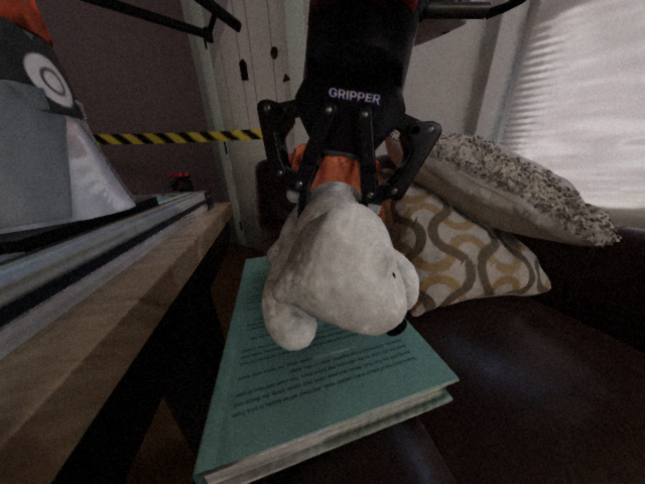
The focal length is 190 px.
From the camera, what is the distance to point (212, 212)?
0.396 meters

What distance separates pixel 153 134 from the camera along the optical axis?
3.108 feet

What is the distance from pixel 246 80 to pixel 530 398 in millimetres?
2027

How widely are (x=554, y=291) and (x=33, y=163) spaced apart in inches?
36.62

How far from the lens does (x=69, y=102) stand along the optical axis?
0.168 metres

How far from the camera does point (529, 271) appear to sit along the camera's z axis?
0.443 metres

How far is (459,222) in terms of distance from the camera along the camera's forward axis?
46.8cm

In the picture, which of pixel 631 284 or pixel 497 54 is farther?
pixel 497 54

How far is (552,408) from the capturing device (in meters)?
0.271

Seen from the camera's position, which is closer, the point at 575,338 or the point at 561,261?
the point at 575,338

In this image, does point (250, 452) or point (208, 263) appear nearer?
point (250, 452)

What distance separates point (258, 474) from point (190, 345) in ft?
0.560

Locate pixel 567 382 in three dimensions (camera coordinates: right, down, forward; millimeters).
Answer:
(380, 218, 299)

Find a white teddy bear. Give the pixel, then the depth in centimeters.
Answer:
[310,269], 9.9 centimeters

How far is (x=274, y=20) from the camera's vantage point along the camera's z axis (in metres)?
1.195

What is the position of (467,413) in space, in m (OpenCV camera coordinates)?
(0.206, 0.244, 0.274)

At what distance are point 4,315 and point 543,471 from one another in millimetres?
496

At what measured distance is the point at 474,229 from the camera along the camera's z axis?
0.459 metres
